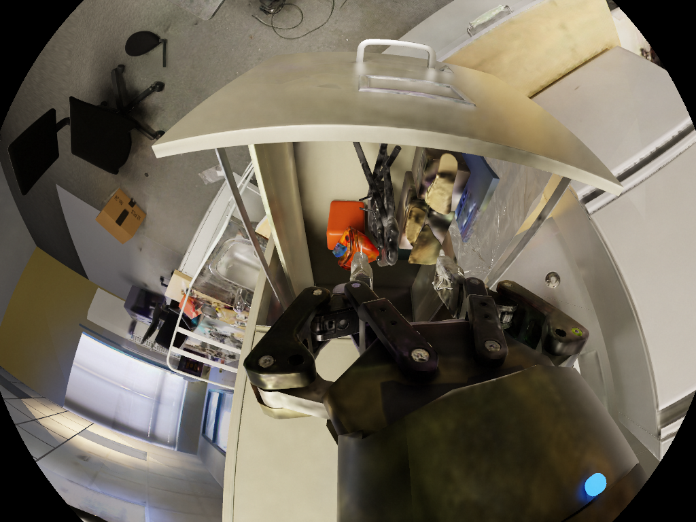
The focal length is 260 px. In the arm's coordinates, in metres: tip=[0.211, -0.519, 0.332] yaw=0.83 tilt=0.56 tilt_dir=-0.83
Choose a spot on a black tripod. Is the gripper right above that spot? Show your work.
Black tripod: pixel (391, 234)
Spot straight below the gripper: (378, 107)
Gap right in the image ≈ 0.008 m
Gap up in the image ≈ -0.075 m
Image right, in the arm's axes = (cos(yaw), sin(yaw)) = (cos(0.83), sin(0.83)) = (0.675, 0.738)
Image up, in the arm's axes = (-sin(yaw), cos(yaw)) = (-0.738, 0.675)
Move = gap right · image right + gap up · image up = 0.008 · (0.675, 0.738) + (-0.075) · (-0.738, 0.675) = (0.061, -0.045) m
Target = tip + move = (0.211, -0.519) + (0.061, -0.045) = (0.272, -0.564) m
Distance to move = √(0.061² + (-0.045)²) = 0.076 m
Lined up (within 0.02 m)? 0.076 ≥ 0.02, so no
